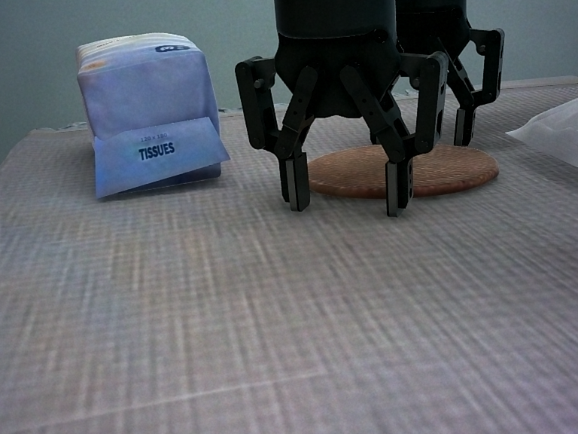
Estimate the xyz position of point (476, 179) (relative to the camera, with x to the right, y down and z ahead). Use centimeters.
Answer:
(13.5, -2.7, 57.1)

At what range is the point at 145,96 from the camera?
61.4 centimetres

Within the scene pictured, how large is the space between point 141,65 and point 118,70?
1.8cm

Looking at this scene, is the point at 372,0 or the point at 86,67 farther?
the point at 86,67

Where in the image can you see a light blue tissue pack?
(144, 119)

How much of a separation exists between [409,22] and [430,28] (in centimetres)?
1.9

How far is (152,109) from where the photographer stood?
0.618m

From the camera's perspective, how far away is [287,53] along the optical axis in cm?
50.7

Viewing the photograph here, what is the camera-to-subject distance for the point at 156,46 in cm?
63.9

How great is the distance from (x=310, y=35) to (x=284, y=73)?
47 mm

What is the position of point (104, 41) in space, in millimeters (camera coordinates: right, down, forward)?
(-168, -159, 723)

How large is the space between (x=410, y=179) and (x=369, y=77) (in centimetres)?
7.4

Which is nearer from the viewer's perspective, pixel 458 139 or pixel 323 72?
pixel 323 72

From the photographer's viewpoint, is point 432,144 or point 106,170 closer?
point 432,144

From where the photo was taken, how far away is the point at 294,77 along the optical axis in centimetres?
51.0

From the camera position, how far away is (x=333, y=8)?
0.460 metres

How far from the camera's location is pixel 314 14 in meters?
0.463

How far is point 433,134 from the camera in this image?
488mm
